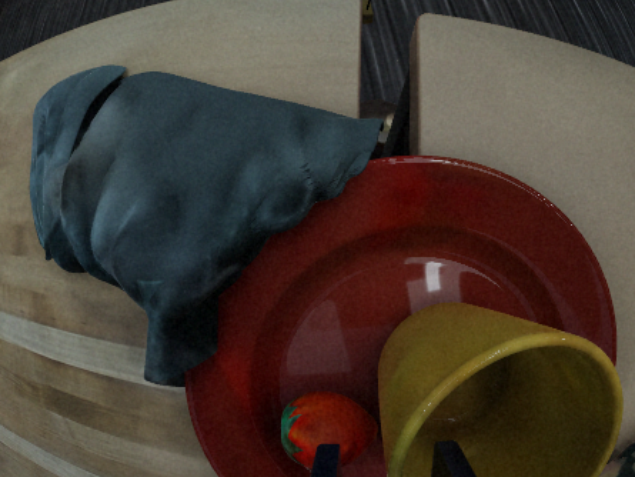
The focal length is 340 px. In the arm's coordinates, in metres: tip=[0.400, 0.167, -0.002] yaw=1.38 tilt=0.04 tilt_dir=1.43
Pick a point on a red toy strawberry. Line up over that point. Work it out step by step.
Red toy strawberry: pixel (356, 424)
Where the gripper would land: (369, 371)
Gap right in the picture ≈ -0.008 m
Gap up in the picture ≈ -0.017 m
Picture right, in the arm's axes = (cos(yaw), sin(yaw)) = (cos(1.38), sin(1.38)) = (0.190, 0.982)
Picture up, in the arm's axes = (-sin(yaw), cos(yaw)) = (-0.982, 0.190)
Move = gap right × picture right + gap up × picture up = -0.008 × (0.190, 0.982) + (-0.017) × (-0.982, 0.190) = (0.015, -0.011) m
Target = tip + move = (0.400, 0.167) + (0.015, -0.011) = (0.415, 0.156) m
Distance to move = √(0.015² + (-0.011)²) = 0.019 m
Lined up to begin with (within 0.02 m)? 0.019 < 0.02, so yes
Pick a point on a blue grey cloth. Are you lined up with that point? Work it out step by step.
Blue grey cloth: pixel (124, 184)
Where the gripper would land: (369, 371)
Gap right in the picture ≈ -0.129 m
Gap up in the picture ≈ 0.100 m
Picture right, in the arm's axes = (cos(yaw), sin(yaw)) = (cos(1.38), sin(1.38)) = (0.190, 0.982)
Picture up, in the arm's axes = (-sin(yaw), cos(yaw)) = (-0.982, 0.190)
Move = gap right × picture right + gap up × picture up = -0.129 × (0.190, 0.982) + 0.100 × (-0.982, 0.190) = (-0.123, -0.108) m
Target = tip + move = (0.400, 0.167) + (-0.123, -0.108) = (0.277, 0.059) m
Distance to move = √((-0.123)² + (-0.108)²) = 0.164 m
Lined up (within 0.02 m)? 0.164 ≥ 0.02, so no
